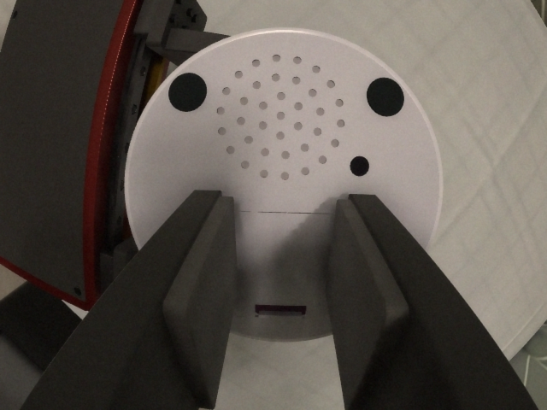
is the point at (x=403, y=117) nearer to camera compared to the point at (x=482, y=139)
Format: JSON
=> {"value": true}
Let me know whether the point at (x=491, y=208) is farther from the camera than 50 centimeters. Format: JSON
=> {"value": false}
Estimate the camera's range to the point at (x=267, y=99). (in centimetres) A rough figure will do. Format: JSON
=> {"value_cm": 6}
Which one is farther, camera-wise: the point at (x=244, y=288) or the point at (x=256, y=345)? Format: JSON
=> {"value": "point at (x=256, y=345)"}
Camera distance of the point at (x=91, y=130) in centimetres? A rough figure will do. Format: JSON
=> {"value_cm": 8}
